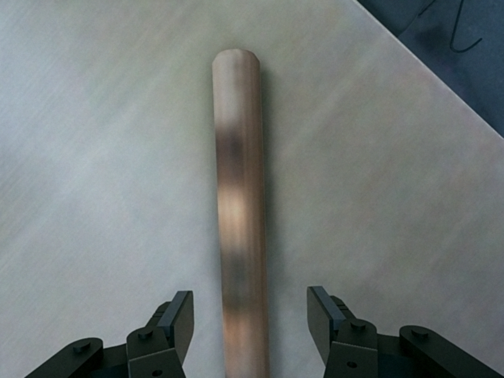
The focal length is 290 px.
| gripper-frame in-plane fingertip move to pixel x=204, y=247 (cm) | left: 2.9 / up: 2.0 |
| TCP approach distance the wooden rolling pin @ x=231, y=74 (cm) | 1.4 |
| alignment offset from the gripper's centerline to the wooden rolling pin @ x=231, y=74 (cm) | left: 1.0 / up: 11.8 |
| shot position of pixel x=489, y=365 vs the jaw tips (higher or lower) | lower |
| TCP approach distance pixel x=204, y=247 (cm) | 4.2 |
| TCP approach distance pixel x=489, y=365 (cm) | 4.3 |
